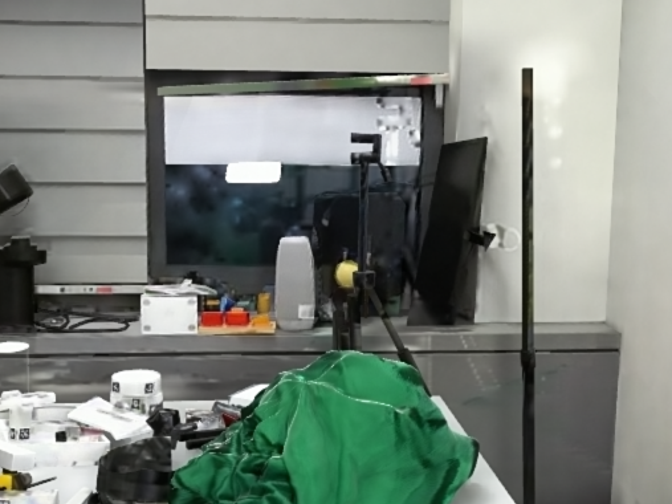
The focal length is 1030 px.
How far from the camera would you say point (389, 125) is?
301 cm.
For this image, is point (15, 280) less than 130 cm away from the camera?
No.
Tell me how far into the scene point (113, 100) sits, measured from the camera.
290 cm.
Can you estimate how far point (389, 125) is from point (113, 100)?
79 cm.
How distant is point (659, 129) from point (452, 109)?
59 cm.
